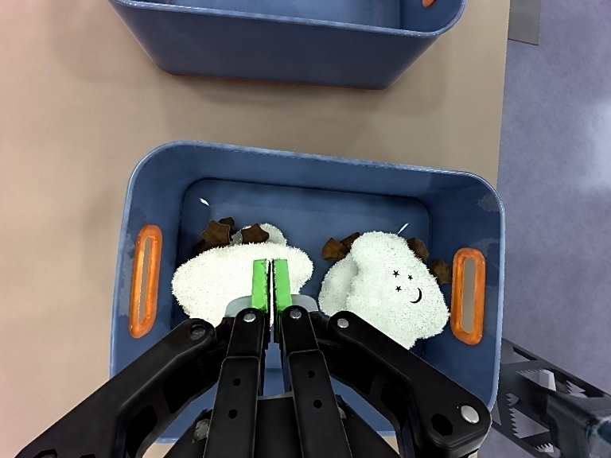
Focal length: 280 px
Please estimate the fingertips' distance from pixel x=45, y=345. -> 25.1 cm
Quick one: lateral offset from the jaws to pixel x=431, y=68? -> 19.2 cm right
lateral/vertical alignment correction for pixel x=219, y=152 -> 3.1 cm left, then 5.1 cm up
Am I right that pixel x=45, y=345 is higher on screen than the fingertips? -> no
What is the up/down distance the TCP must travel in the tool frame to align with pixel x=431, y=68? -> 10.5 cm up
